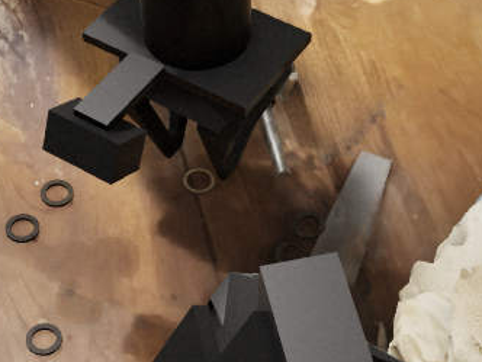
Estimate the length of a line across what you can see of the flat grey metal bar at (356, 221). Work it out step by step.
True size ≈ 2.7 cm
Edges: (329, 212), (373, 227)
Size in pixels = √((373 - 329)² + (227 - 212)²) = 46 px
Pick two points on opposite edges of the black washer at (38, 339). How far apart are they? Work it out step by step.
True size ≈ 2.0 cm
Edges: (26, 339), (62, 339)
Size in pixels = 62 - 26 = 36 px
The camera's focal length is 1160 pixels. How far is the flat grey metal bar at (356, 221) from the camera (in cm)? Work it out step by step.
Depth = focal length · true size / size in pixels = 1160 · 2.7 / 46 = 68.1 cm
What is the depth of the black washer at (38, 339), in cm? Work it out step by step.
Depth = focal length · true size / size in pixels = 1160 · 2.0 / 36 = 64.4 cm
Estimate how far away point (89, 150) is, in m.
0.559
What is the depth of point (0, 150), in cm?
71.4
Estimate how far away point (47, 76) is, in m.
0.752
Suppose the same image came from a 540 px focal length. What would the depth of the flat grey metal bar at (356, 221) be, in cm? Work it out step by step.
Depth = focal length · true size / size in pixels = 540 · 2.7 / 46 = 31.7 cm
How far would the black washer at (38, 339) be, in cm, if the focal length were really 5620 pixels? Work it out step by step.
Depth = focal length · true size / size in pixels = 5620 · 2.0 / 36 = 312.2 cm
